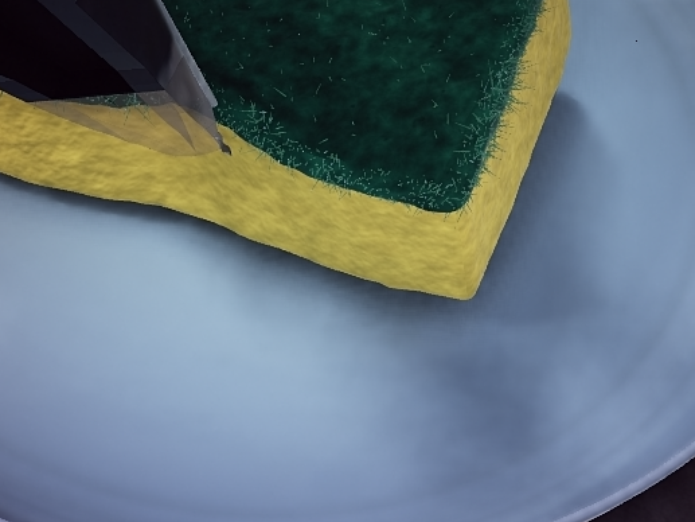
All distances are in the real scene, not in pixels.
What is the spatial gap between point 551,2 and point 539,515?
8.8 cm

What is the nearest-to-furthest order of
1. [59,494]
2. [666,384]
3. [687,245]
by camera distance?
[59,494]
[666,384]
[687,245]

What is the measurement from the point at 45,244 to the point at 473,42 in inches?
3.08

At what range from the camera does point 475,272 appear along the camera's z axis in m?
0.29

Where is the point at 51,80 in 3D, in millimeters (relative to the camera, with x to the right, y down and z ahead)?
(-45, -28, 284)

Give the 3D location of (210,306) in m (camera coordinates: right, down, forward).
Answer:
(-0.022, 0.007, 0.303)

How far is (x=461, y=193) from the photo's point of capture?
0.28 meters

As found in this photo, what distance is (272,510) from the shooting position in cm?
28.1

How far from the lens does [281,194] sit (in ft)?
0.96

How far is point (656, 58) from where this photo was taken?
1.128ft

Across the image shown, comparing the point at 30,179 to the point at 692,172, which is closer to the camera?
the point at 30,179

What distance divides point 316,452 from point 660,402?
2.17 inches

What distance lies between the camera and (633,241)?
319 mm

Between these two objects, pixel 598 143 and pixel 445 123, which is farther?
pixel 598 143

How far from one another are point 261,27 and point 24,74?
3.9cm

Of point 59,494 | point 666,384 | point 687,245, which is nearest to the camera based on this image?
point 59,494

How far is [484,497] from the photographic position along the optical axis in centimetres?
28.3

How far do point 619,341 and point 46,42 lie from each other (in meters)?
0.10

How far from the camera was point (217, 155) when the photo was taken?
296 millimetres

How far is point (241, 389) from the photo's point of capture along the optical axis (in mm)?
294

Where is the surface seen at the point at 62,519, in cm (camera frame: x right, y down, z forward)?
(-4.2, 3.8, 27.2)

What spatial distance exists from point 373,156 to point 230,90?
0.03 metres
